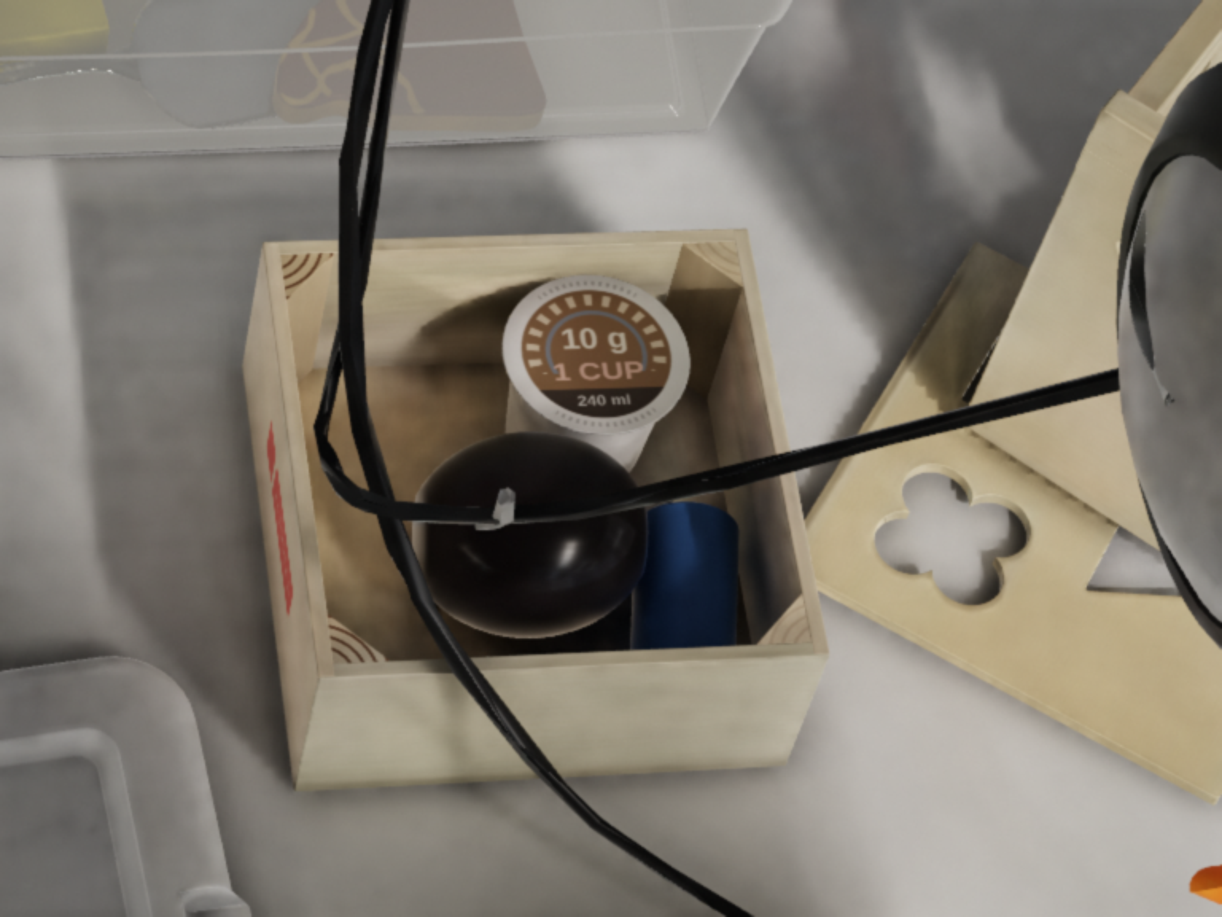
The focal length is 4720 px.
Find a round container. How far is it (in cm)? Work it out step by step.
Location: (560, 368)
Opposite edges: (502, 336), (682, 394)
Apparent size = √((682 - 502)² + (394 - 336)²) = 189 px
Physical size ≈ 5.0 cm
Distance from the camera = focal length · physical size / apparent size = 4720 · 5.0 / 189 = 124.9 cm
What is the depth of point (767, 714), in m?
1.226
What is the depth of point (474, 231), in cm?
132.9
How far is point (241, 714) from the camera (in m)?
1.239
